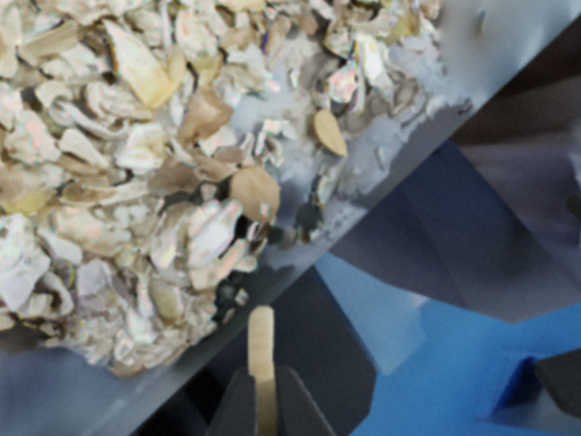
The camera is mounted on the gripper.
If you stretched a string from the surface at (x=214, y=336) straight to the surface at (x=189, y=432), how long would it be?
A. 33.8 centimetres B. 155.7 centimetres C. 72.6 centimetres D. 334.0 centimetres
C

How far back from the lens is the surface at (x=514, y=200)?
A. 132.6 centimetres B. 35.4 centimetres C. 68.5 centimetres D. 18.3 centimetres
C

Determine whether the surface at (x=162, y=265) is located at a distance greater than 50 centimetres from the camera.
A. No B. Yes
A

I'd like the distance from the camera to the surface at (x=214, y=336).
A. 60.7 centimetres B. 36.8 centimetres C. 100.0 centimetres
B

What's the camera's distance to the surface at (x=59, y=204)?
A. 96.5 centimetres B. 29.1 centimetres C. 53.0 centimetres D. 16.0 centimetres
B

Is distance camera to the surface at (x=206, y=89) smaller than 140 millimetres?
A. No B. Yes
A

